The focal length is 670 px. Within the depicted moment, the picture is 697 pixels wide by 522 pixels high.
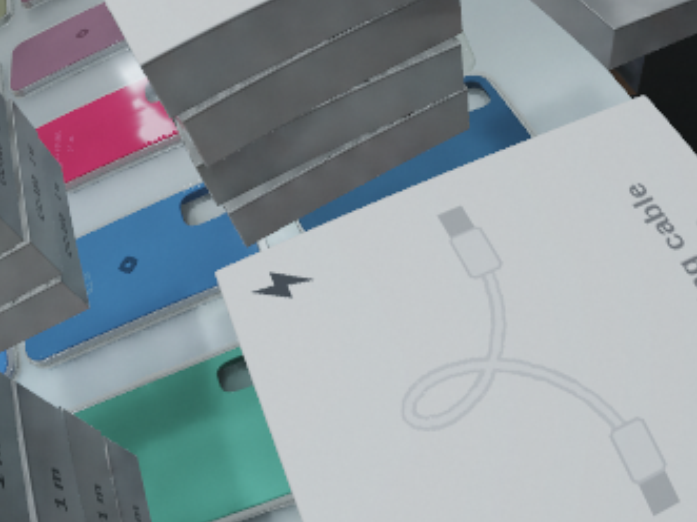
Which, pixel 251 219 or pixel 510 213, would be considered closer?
pixel 510 213

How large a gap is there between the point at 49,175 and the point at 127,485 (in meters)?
0.115

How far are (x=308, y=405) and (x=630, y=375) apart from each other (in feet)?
0.145

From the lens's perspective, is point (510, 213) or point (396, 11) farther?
point (396, 11)

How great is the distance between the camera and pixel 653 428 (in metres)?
0.080

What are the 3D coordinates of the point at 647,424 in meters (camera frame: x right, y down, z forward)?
(0.040, 0.020, 0.080)

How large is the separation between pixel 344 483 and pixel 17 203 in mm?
138

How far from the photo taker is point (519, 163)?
0.343 feet

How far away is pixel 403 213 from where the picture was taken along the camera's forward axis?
10.3 cm

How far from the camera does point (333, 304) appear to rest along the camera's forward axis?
0.317ft

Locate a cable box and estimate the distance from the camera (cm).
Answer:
(245, 110), 16.0 cm

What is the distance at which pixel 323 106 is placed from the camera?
174 millimetres

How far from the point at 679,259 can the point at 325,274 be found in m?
0.053

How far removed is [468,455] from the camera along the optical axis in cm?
8.2

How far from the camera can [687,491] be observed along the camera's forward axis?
75mm

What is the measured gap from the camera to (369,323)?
0.094m

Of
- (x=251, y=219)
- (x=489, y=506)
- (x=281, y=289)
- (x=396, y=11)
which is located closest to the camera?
(x=489, y=506)

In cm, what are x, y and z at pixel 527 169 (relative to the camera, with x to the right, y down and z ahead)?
(2.8, -1.5, 10.4)
